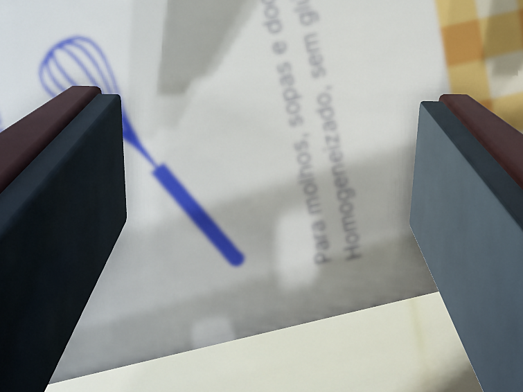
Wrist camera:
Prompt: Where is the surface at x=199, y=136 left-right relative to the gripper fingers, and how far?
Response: From here, 1.2cm to the left.

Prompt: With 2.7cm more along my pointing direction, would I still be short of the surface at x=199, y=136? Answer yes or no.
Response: no

